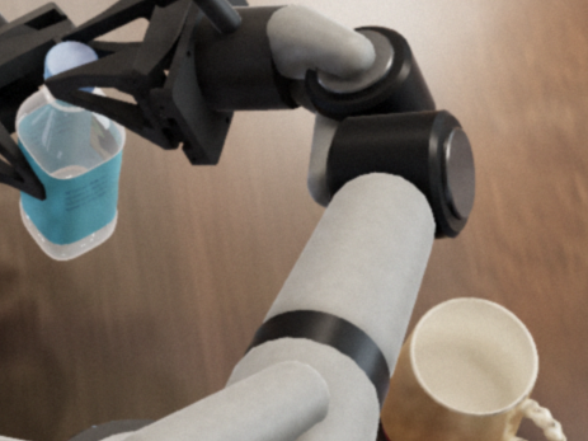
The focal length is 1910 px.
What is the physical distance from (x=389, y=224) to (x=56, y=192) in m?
0.32

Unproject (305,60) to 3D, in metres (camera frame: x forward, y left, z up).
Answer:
(0.984, -0.006, 0.082)

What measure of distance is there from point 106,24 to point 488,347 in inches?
13.76

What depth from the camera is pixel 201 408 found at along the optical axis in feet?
2.39

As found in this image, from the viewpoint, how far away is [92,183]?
1.15m

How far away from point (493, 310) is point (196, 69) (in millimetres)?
287

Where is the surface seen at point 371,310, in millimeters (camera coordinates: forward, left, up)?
(831, -34, -39)

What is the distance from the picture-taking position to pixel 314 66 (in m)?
0.98

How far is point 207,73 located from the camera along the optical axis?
102.3 cm

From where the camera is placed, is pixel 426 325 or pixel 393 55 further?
pixel 426 325

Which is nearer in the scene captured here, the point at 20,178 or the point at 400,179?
the point at 400,179

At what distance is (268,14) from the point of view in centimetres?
101.7

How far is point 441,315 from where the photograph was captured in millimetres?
1211

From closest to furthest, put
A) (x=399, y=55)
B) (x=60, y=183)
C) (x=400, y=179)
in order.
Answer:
(x=400, y=179) → (x=399, y=55) → (x=60, y=183)

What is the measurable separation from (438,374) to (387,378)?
0.44 meters

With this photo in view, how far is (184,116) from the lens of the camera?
3.326 ft

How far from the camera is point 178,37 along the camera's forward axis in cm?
103.1

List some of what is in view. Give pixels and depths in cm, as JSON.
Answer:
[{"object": "cream mug", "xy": [473, 414], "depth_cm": 115.9}]
